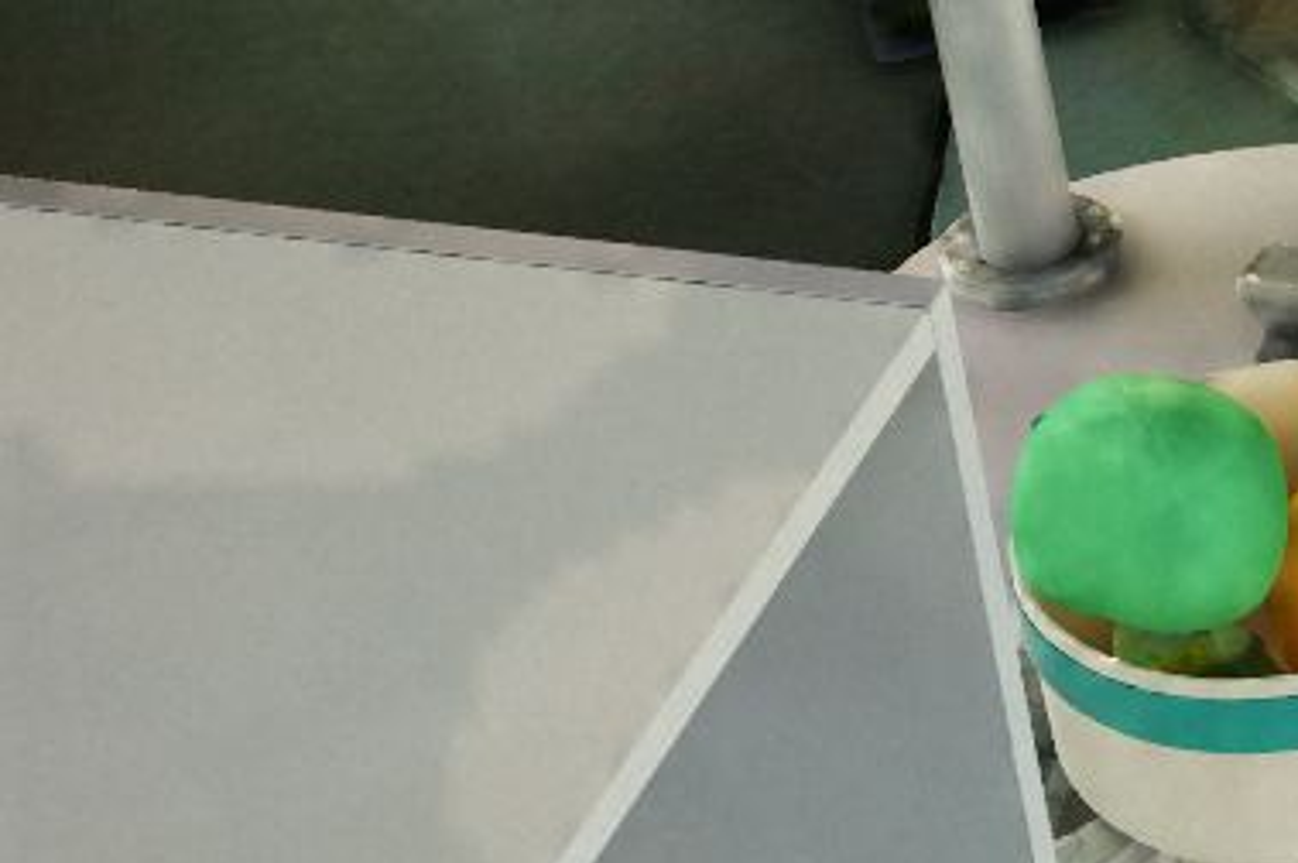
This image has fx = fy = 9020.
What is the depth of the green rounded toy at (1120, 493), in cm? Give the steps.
True size ≈ 6.1 cm
Endpoints: (1017, 468), (1287, 535)
Apparent size = √((1287 − 1017)² + (535 − 468)²) = 278 px
Distance from the camera = focal length × true size ÷ apparent size = 9020 × 6.1 ÷ 278 = 197.9 cm
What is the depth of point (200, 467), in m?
1.568
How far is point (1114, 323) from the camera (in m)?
2.238
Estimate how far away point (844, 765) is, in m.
1.655
